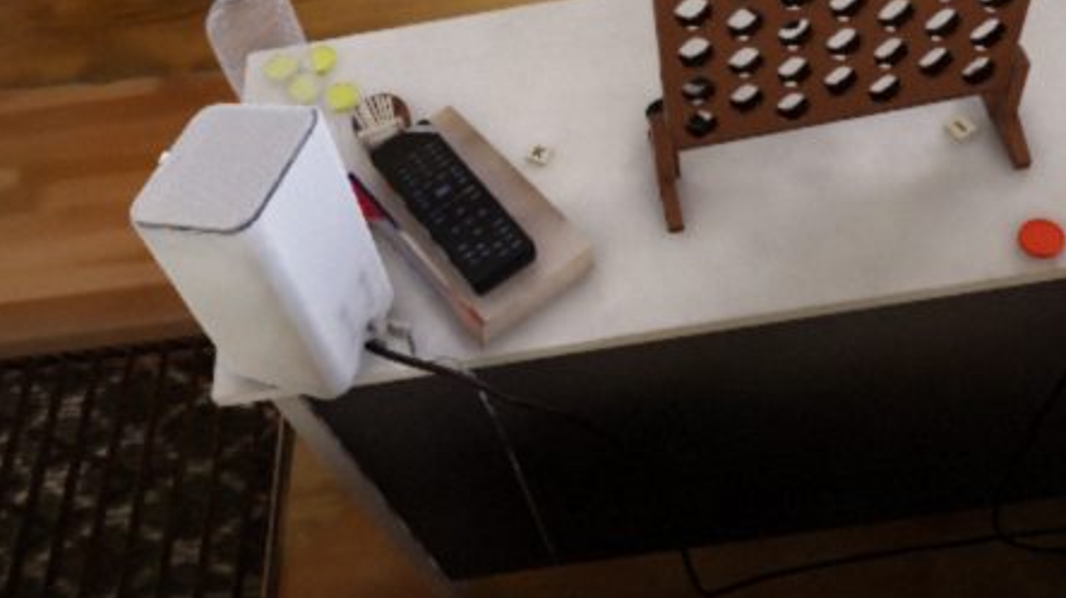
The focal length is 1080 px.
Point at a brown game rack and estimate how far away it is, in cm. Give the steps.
Position in the image: (949, 82)
Edge pixels: (660, 79), (1027, 12)
Apparent size = √((1027 - 660)² + (79 - 12)²) = 373 px
Real size ≈ 25.3 cm
Depth = focal length · real size / apparent size = 1080 · 25.3 / 373 = 73.3 cm
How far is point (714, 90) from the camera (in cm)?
78.0
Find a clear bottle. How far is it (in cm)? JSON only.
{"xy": [246, 22], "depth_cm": 77.8}
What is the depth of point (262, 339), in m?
0.723
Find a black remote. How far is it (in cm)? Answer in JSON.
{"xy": [416, 166], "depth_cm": 83.2}
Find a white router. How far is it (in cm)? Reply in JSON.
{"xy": [265, 224], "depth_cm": 62.5}
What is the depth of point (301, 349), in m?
0.717
